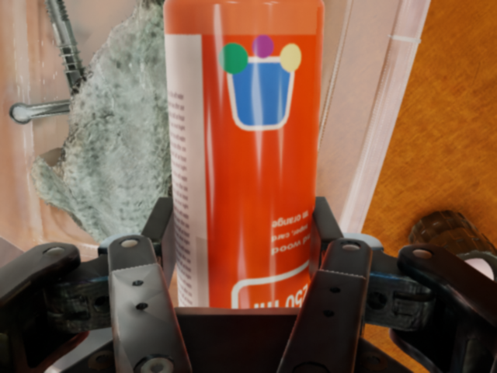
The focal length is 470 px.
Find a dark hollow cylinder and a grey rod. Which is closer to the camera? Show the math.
Dark hollow cylinder: pixel (437, 224), depth ≈ 40.3 cm
Grey rod: pixel (62, 30), depth ≈ 32.8 cm
Compare the depths: 32.8 < 40.3
Closer: grey rod
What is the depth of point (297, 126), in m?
0.14
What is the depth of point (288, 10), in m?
0.12
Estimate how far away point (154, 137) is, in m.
0.33
